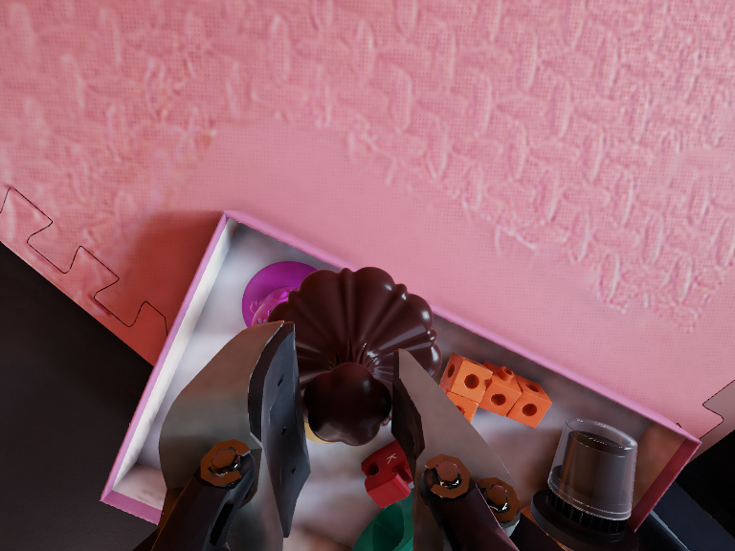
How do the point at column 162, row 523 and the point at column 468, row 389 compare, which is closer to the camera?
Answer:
point at column 162, row 523
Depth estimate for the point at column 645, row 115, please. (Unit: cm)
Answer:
22.4
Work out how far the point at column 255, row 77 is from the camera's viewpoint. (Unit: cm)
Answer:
21.5
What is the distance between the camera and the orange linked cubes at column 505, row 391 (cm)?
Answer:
23.2
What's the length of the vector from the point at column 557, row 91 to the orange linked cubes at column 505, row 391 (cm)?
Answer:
17.0
